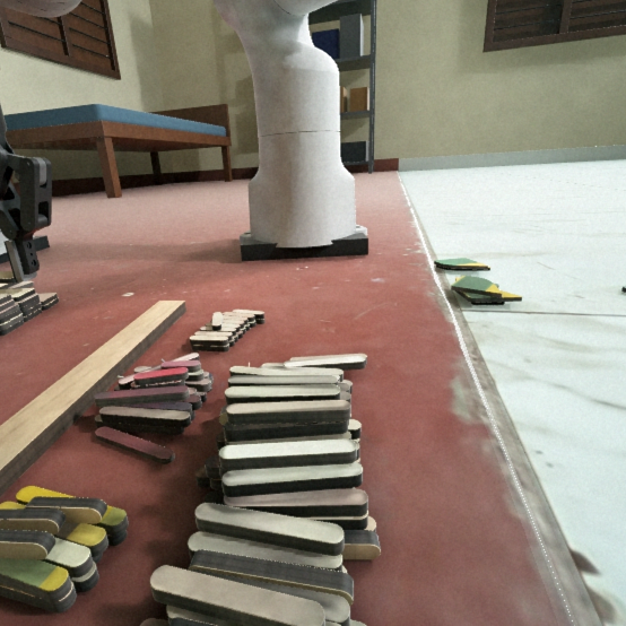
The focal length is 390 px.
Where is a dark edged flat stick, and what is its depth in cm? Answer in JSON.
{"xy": [272, 484], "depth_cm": 13.0}
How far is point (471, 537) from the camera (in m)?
0.131
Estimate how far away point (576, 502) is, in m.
0.152
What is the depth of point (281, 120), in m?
0.476
